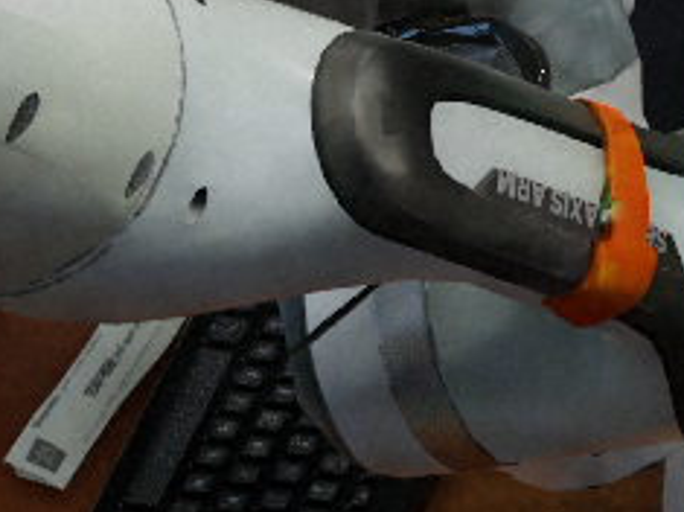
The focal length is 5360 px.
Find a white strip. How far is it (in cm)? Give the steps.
Location: (45, 440)
Endpoints: (67, 372), (116, 407)
Size in pixels = sqrt((116 - 67)**2 + (407 - 372)**2) = 60 px
Real size ~ 2.8 cm
Distance from the camera = focal length * real size / size in pixels = 5360 * 2.8 / 60 = 250.1 cm
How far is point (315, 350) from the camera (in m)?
1.714
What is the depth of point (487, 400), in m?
1.693
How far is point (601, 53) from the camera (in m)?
1.765
